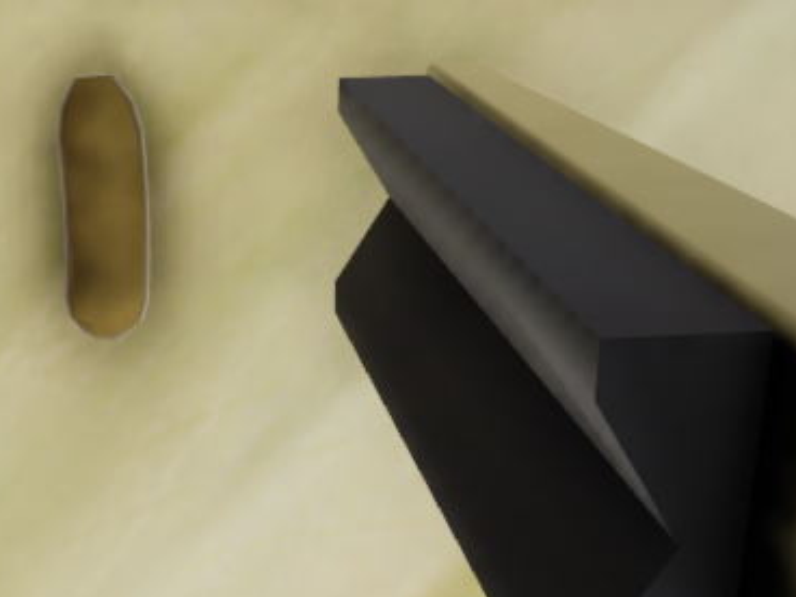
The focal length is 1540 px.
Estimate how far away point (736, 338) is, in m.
0.065
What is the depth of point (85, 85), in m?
0.144
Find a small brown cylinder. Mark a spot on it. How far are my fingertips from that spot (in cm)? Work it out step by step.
Where the fingertips would meet: at (97, 203), depth ≈ 12.9 cm
Small brown cylinder: at (94, 232), depth ≈ 14.7 cm
Ahead = object depth - fingertip depth = 14.7 - 12.9 = 1.8 cm
Right of the fingertips ≈ -0.2 cm
Down from the fingertips ≈ 0.0 cm
Distance = sqrt(ahead^2 + right^2 + down^2) = sqrt(1.8^2 + (-0.2)^2 + 0.0^2) = 1.8 cm
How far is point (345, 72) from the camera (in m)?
0.152
